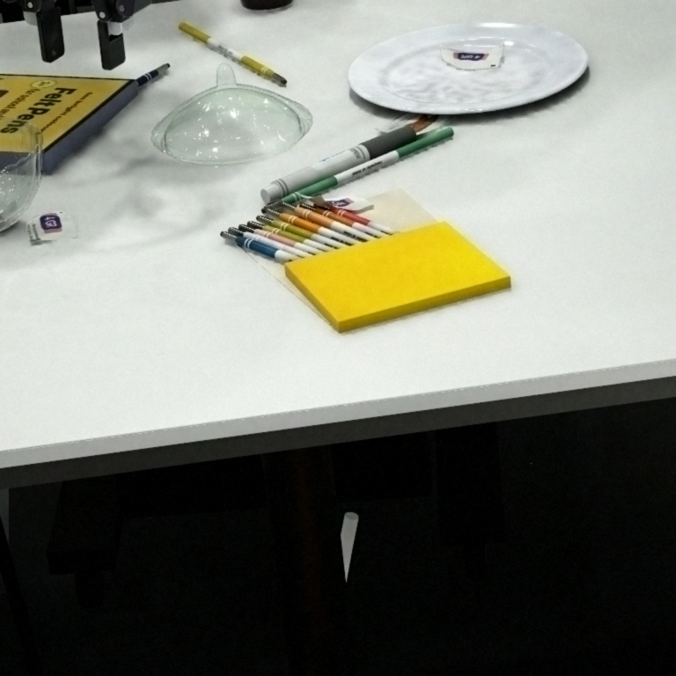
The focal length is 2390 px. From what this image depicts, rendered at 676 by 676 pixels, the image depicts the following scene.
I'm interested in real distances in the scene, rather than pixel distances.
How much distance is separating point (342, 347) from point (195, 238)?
207 millimetres

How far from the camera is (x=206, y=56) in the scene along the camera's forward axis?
197.7 cm

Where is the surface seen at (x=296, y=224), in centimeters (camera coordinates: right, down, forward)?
(-2.9, -7.9, 165.7)

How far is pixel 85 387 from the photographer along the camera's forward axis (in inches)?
58.62

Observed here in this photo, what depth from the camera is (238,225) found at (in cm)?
167.8

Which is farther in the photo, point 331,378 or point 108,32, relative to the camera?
point 108,32

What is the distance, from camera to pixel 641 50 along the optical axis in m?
1.896

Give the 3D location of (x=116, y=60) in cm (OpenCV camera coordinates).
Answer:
(-16.0, -20.1, 172.4)

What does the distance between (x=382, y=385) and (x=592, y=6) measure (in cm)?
64.7

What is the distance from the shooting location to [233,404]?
57.16 inches

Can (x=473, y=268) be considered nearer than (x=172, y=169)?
Yes

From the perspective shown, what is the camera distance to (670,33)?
6.309 feet

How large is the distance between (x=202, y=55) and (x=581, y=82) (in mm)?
330

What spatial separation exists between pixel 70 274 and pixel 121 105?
291 millimetres

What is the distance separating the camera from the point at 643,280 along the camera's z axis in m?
1.544

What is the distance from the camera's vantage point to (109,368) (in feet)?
4.950

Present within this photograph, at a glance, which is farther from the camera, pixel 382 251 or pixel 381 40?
pixel 381 40
